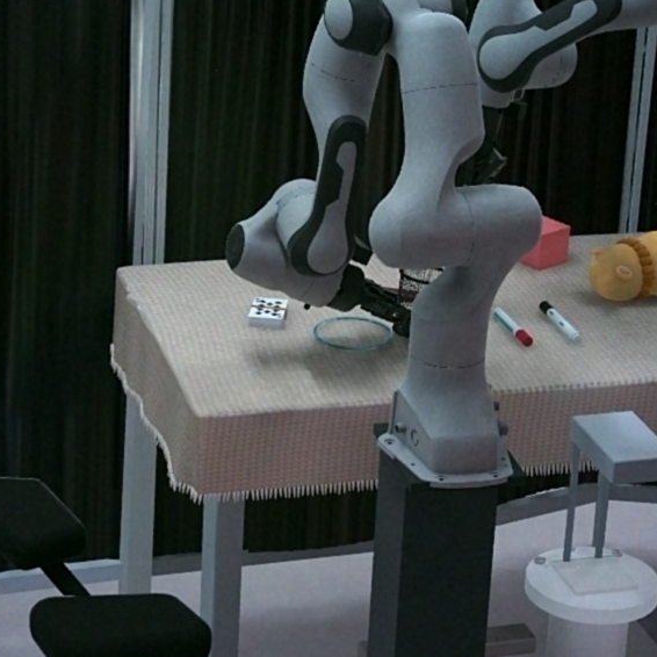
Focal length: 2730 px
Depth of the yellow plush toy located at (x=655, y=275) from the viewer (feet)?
14.9

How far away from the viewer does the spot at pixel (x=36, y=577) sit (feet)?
15.7

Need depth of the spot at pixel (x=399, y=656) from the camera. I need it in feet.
13.2

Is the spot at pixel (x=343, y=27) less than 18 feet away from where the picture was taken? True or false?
true

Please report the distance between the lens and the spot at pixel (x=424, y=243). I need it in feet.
12.4

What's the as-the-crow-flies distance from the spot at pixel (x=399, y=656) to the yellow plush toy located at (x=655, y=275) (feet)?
2.9

